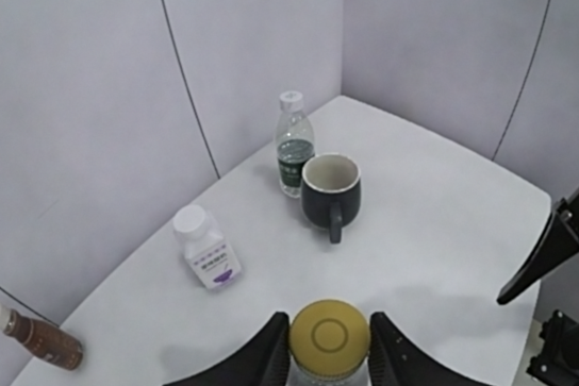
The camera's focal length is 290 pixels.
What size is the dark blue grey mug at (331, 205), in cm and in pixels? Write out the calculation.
Physical size ≈ 13.4 cm
Endpoints: (331, 153), (331, 244)
Size in pixels = 244 − 153 = 91 px
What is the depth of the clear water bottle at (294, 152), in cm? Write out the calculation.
Physical size ≈ 5.8 cm
Endpoints: (275, 152), (315, 152)
Size in pixels = 315 − 275 = 40 px
Depth = focal length × physical size ÷ size in pixels = 290 × 5.8 ÷ 40 = 42.0 cm
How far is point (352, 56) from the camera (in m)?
0.622
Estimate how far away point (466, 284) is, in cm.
38.2
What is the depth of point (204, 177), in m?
0.488
